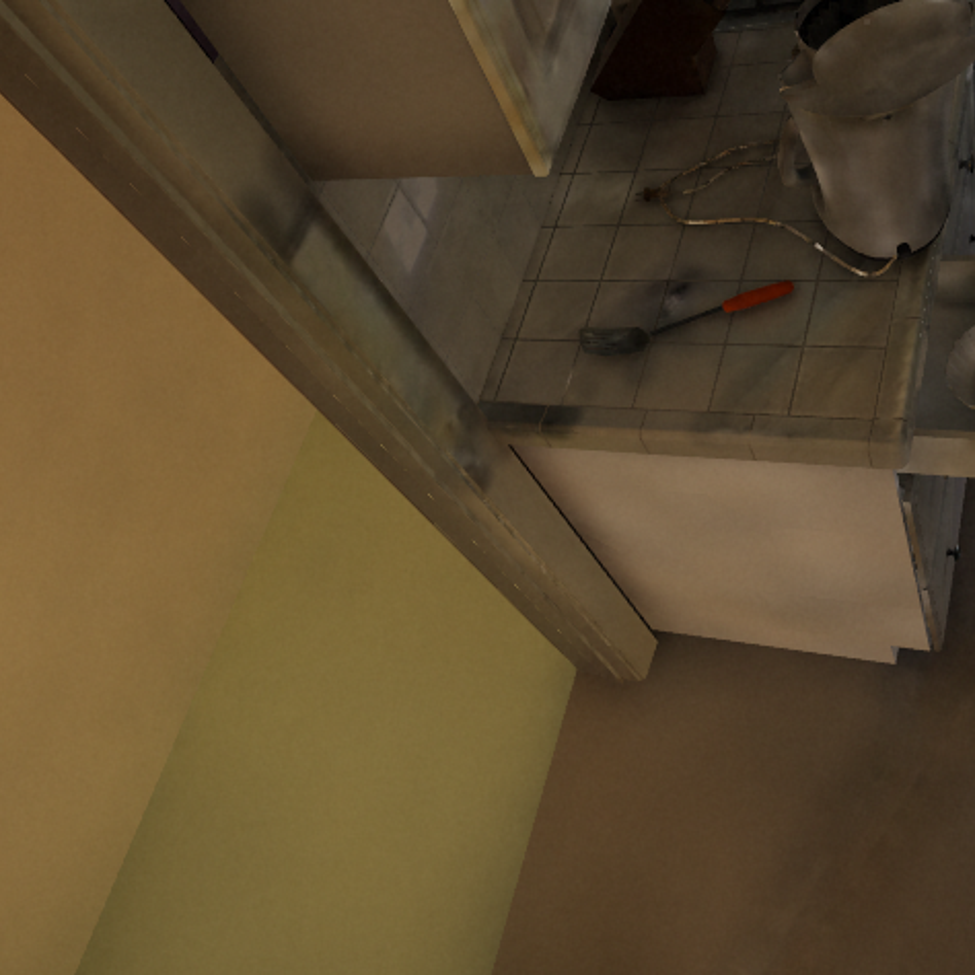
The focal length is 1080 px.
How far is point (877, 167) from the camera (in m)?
1.336
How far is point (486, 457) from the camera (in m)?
1.604
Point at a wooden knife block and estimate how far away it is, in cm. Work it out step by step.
Location: (648, 31)
Edge pixels: (602, 50), (715, 50)
Span in pixels = 715 - 602 = 113 px
Physical span ≈ 18.9 cm
Depth = focal length · physical span / span in pixels = 1080 · 18.9 / 113 = 180.6 cm
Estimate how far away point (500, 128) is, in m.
1.079
